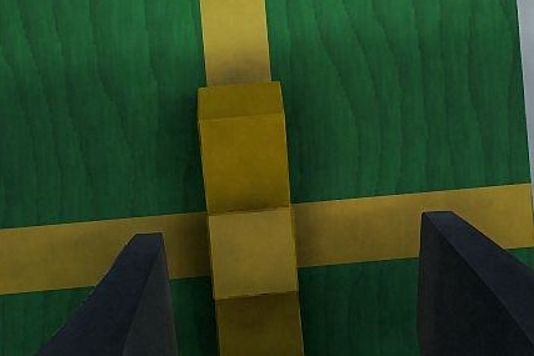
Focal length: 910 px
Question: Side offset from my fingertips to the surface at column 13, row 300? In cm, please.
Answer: About 4.3 cm left.

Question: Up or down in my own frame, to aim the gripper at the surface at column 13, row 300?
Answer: Move the gripper down.

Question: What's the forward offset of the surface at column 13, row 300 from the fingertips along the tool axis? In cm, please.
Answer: 1.5 cm from the fingertips.

